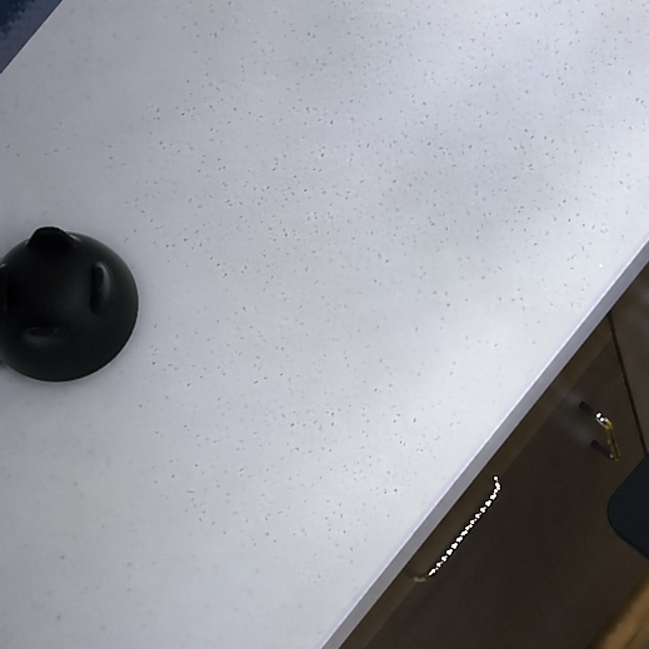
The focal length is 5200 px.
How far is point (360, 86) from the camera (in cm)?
408.3
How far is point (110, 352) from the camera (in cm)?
400.9
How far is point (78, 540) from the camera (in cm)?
397.2
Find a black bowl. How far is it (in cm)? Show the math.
Position in the image: (54, 293)
Opposite edges: (69, 231), (69, 381)
Span in the image = 381 - 231 = 150 px
True span ≈ 11.6 cm
Depth = focal length × true span / span in the image = 5200 × 11.6 / 150 = 402.1 cm
